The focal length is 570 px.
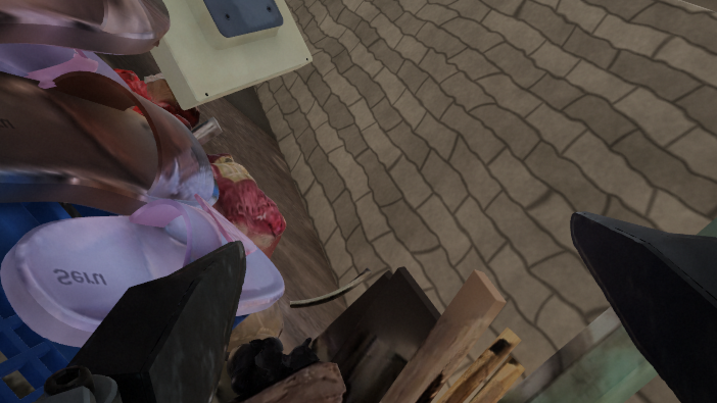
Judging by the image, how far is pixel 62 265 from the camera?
207 millimetres

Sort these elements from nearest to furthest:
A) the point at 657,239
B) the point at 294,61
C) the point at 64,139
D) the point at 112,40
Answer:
1. the point at 657,239
2. the point at 64,139
3. the point at 112,40
4. the point at 294,61

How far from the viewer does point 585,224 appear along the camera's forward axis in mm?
123

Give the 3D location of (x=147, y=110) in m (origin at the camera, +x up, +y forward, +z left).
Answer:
(0.045, 0.285, 0.105)

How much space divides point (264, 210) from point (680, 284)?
76.5 cm

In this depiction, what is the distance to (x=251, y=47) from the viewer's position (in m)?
0.542

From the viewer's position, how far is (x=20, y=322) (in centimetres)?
38.3

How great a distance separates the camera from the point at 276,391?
759 millimetres

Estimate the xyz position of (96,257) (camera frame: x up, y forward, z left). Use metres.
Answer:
(-0.022, 0.226, 0.103)

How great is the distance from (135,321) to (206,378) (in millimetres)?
18

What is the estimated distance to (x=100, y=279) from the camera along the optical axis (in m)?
0.218

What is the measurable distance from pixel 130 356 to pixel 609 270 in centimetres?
8.8

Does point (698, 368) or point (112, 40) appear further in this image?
point (112, 40)

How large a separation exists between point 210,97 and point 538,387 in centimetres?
34.0

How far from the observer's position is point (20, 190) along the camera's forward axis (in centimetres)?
22.0

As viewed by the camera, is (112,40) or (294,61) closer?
(112,40)

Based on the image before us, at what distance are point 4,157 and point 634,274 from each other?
0.729 ft

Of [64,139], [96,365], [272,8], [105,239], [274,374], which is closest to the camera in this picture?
[96,365]

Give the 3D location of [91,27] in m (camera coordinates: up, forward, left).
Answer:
(0.088, 0.290, 0.135)

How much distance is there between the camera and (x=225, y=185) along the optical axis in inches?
30.92

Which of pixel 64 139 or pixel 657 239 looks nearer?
pixel 657 239

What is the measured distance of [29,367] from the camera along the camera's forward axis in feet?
1.199

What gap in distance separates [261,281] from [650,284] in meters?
0.260
